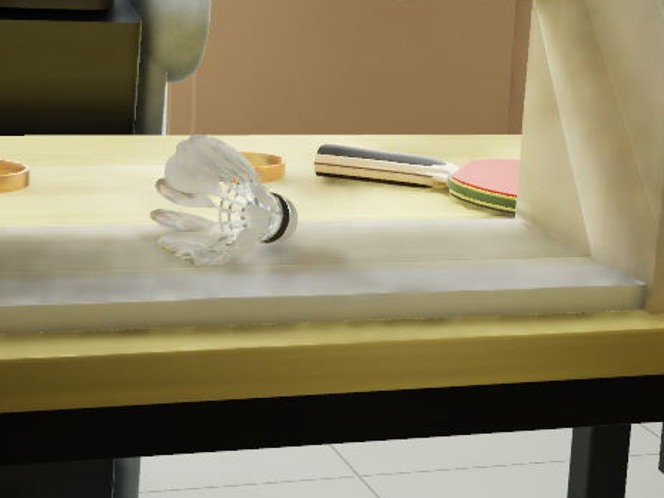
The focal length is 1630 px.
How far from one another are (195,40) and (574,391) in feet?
2.025

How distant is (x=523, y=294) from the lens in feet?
2.660

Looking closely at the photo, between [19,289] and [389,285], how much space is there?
0.585ft

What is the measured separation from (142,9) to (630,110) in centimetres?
61.0

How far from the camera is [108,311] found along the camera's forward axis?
74.9 centimetres

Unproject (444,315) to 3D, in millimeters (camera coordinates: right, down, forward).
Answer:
(55, 33, 800)

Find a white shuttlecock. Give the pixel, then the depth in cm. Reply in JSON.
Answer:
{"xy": [271, 212], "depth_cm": 85.1}

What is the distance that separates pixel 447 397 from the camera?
826 mm

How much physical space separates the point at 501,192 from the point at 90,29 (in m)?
0.430

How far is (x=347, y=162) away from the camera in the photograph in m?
1.148

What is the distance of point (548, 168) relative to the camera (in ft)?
3.092

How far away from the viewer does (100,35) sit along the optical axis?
4.377 feet

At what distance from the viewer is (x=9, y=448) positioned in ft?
2.498

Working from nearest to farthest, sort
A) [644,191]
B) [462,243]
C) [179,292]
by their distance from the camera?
1. [179,292]
2. [644,191]
3. [462,243]

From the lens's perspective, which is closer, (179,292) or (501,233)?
(179,292)

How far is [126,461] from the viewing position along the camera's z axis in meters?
1.513

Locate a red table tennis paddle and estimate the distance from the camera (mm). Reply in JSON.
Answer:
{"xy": [492, 173], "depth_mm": 1127}

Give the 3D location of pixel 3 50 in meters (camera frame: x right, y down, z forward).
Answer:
(-0.263, -0.159, 1.316)

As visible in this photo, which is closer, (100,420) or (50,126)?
(100,420)
